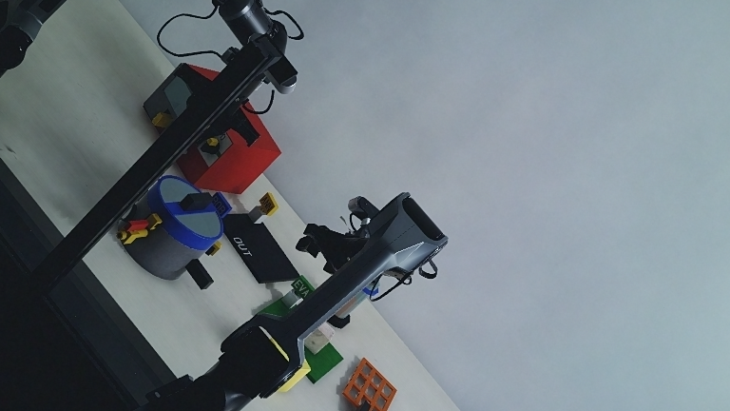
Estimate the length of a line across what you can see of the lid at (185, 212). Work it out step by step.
Physical span ≈ 13.5 cm
Opposite edges: (147, 195), (223, 230)
Span in pixels = √((223 − 147)² + (230 − 195)²) = 84 px
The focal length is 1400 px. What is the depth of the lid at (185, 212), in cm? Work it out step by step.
Depth = focal length × physical span / span in pixels = 1400 × 13.5 / 84 = 225.0 cm
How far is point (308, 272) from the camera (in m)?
2.577
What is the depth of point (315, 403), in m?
2.276
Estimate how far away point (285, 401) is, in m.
2.218
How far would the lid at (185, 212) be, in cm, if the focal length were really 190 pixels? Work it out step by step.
Depth = focal length × physical span / span in pixels = 190 × 13.5 / 84 = 30.5 cm
